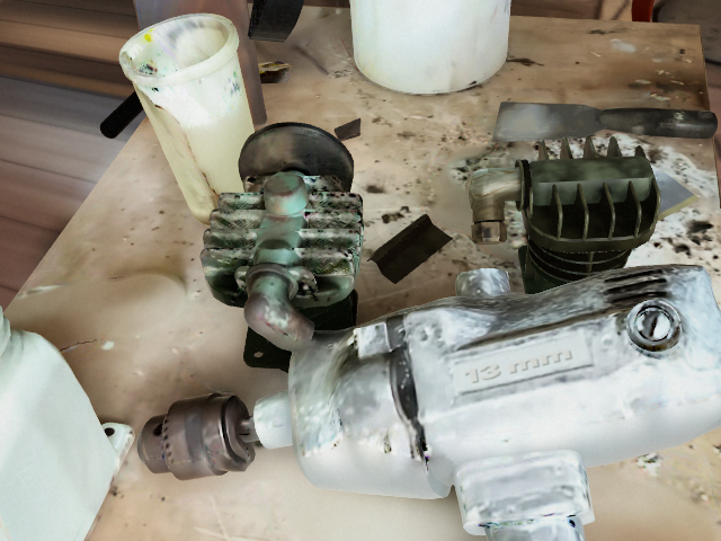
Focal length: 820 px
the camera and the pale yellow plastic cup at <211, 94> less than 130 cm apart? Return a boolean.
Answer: true
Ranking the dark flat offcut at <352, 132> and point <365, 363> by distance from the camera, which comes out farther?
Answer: dark flat offcut at <352, 132>
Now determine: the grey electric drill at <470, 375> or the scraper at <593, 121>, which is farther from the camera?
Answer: scraper
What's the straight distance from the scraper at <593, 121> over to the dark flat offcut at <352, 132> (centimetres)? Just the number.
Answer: 24.3
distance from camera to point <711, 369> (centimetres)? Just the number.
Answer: 42.3
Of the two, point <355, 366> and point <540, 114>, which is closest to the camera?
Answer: point <355, 366>
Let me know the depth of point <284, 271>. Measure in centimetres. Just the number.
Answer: 51.1
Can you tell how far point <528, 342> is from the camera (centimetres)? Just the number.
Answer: 44.2
